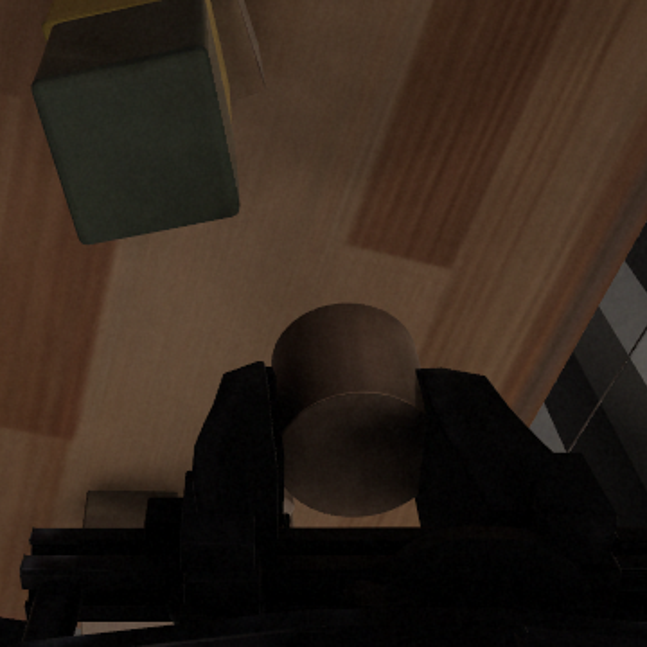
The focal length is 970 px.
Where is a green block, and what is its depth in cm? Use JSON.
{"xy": [155, 94], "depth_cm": 14.2}
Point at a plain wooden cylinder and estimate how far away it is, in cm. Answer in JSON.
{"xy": [335, 398], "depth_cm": 16.0}
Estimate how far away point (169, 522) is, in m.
0.136
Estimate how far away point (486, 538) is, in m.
0.121
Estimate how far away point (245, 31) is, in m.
0.195
